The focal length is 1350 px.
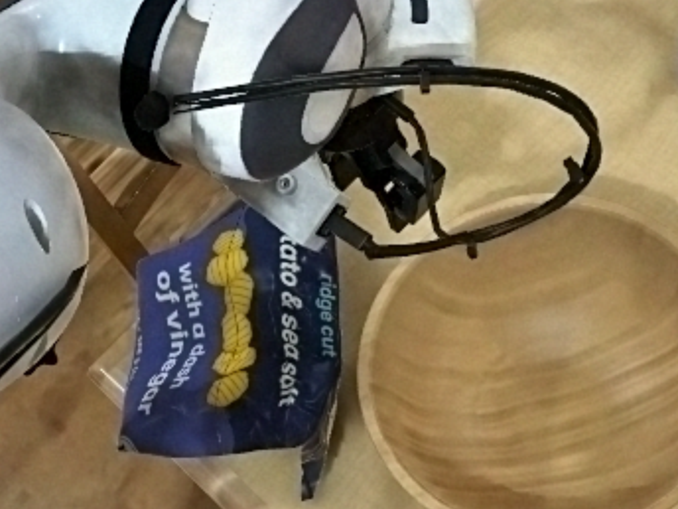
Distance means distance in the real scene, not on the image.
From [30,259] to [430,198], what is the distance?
350 millimetres

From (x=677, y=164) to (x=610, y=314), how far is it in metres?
0.17

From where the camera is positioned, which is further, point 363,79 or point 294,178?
point 294,178

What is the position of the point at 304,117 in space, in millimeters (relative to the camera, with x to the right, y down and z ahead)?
(-17, -66, 650)

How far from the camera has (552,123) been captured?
121.8 cm

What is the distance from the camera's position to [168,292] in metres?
1.13

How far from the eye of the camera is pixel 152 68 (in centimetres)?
64.3

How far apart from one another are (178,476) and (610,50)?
3.385ft

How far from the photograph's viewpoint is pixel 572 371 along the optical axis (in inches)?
43.02

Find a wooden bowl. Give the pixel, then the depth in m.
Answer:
[515, 413], 1.086 m

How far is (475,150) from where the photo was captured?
1222 millimetres

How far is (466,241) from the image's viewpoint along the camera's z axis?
29.60 inches

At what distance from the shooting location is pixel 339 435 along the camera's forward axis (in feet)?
3.68

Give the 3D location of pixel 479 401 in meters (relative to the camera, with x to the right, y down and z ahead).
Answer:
(0.113, 0.118, 1.089)

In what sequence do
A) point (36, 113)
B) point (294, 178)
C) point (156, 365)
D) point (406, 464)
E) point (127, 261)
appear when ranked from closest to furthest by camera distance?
point (36, 113)
point (294, 178)
point (406, 464)
point (156, 365)
point (127, 261)

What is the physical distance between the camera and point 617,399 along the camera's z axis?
1.07 meters

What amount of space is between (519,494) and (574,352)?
129 millimetres

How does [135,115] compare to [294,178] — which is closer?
[135,115]
